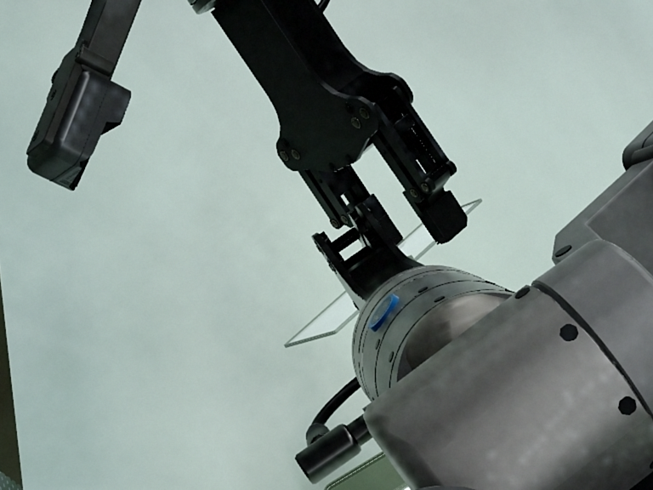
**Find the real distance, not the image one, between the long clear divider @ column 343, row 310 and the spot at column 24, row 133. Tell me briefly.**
Estimated: 14.2 in.

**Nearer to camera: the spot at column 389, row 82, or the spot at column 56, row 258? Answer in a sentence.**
The nearer one is the spot at column 389, row 82.

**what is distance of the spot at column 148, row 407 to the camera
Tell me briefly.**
Close to 28.0 in.

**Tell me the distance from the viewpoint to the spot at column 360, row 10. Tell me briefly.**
36.4 in, roughly.

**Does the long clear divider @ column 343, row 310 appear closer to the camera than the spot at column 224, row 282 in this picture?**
yes

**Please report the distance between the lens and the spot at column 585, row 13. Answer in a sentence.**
I'd estimate 36.1 in.

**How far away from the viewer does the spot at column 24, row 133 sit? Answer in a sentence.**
The depth is 33.5 in.

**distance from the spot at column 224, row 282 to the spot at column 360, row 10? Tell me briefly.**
About 10.5 in apart.

